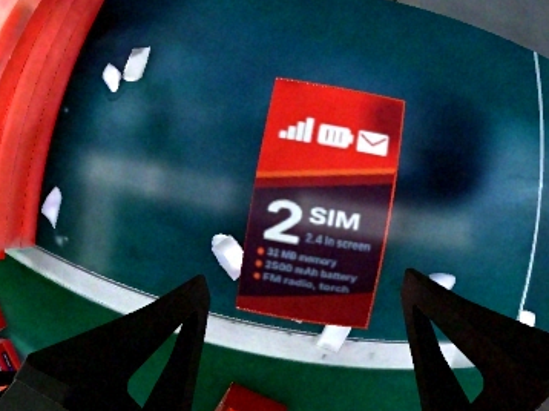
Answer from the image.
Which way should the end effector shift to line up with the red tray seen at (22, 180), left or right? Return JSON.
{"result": "left"}
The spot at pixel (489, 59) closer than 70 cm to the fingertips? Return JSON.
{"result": true}
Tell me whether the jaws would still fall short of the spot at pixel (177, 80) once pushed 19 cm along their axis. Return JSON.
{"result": true}
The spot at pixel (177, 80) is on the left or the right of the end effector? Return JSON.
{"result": "left"}
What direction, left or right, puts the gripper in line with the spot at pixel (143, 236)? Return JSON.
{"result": "left"}
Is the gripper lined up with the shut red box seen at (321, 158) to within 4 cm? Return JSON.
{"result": true}
